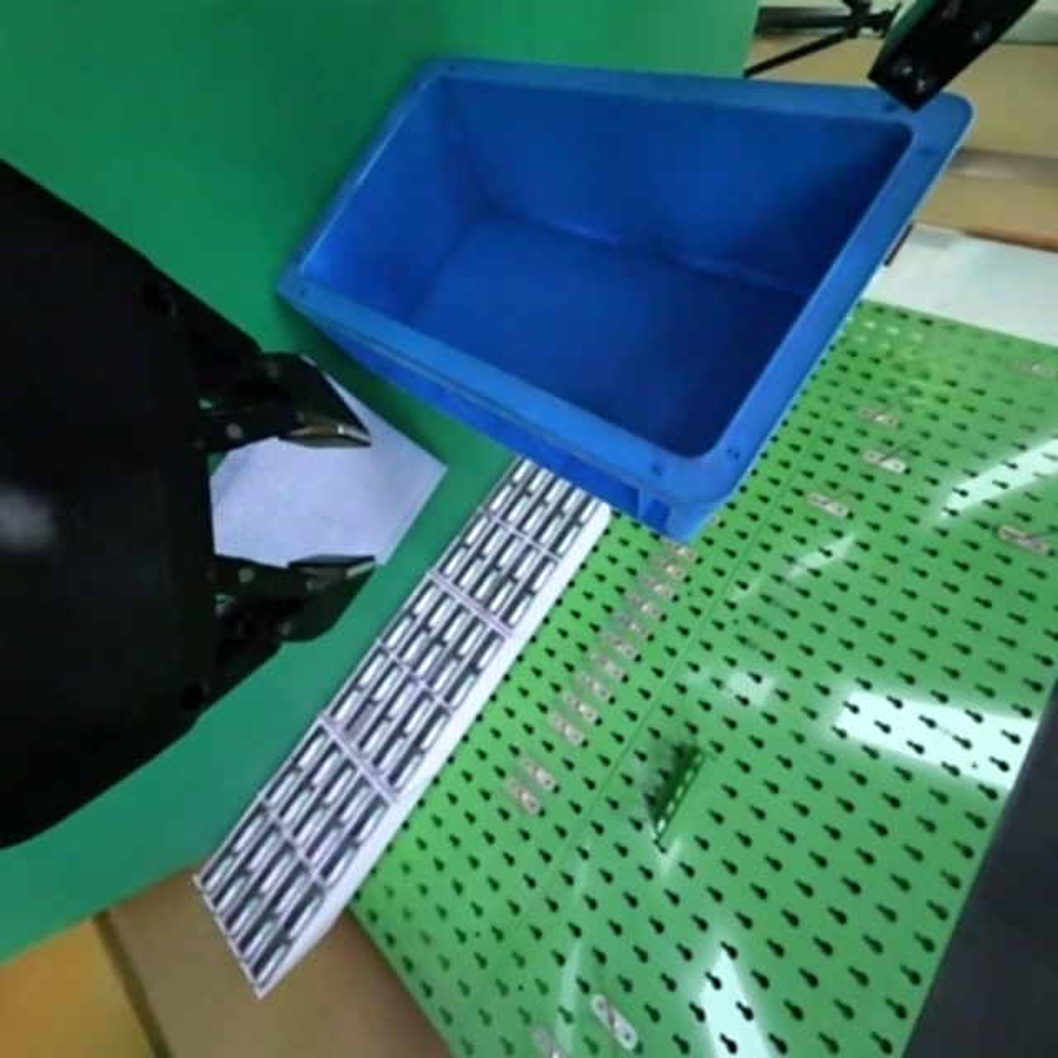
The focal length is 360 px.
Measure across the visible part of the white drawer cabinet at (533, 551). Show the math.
Actual span ≈ 26.0 cm
Edge pixels: (476, 507), (570, 579)
Span in the image = √((570 − 476)² + (579 − 507)²) = 118 px
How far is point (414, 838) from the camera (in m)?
0.717
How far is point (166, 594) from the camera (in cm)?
6.2
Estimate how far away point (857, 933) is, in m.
0.556
